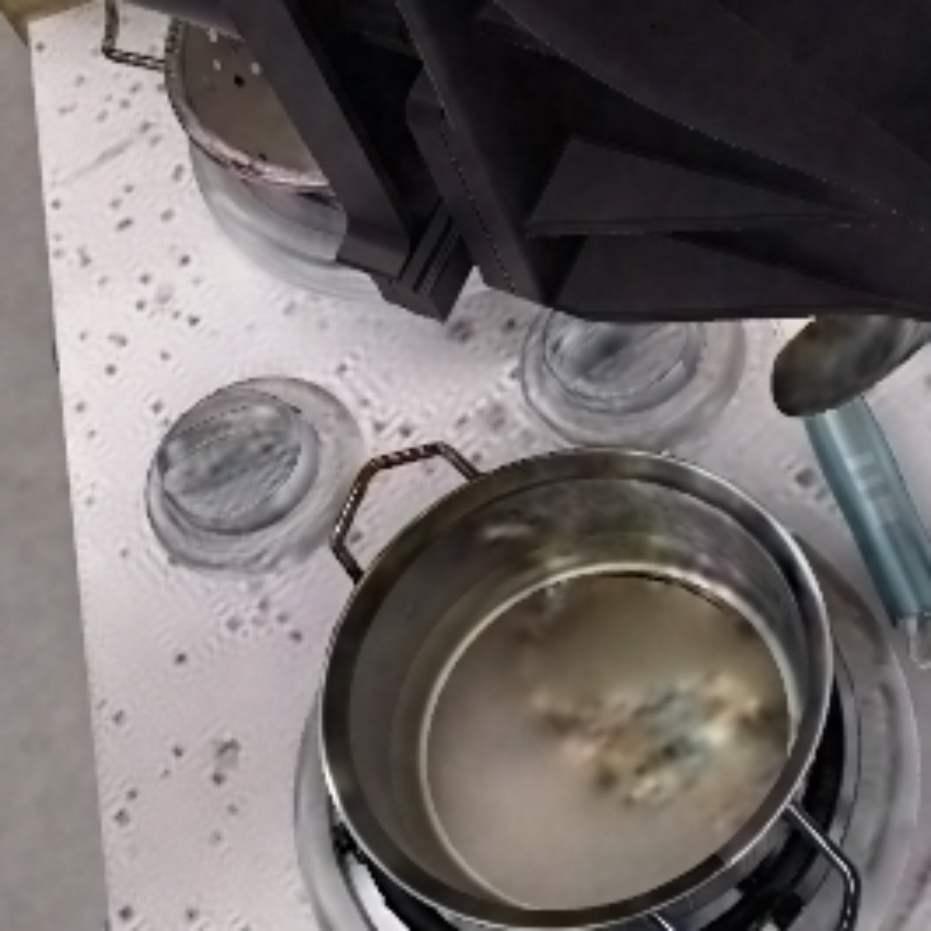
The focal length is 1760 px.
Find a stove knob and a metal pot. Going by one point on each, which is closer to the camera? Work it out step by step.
Stove knob: pixel (229, 463), depth ≈ 40.9 cm
Metal pot: pixel (628, 813), depth ≈ 34.8 cm
Depths: 34.8 < 40.9
Closer: metal pot
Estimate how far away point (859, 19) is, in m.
0.237
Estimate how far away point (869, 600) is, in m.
0.380
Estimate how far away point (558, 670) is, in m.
0.364
